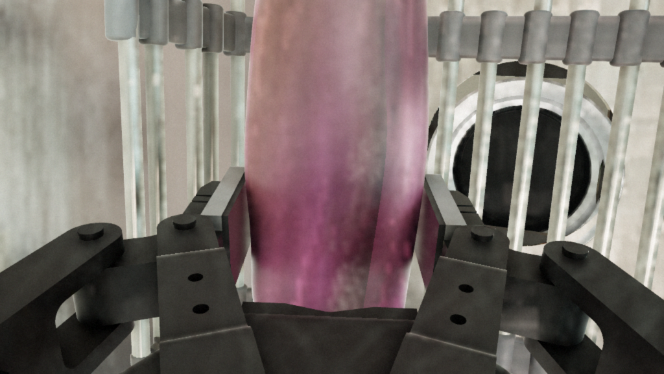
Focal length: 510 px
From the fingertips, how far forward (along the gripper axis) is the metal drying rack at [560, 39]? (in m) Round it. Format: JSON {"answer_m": 0.03}
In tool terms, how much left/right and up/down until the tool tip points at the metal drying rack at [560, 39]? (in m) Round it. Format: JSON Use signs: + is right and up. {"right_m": 0.07, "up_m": 0.05}
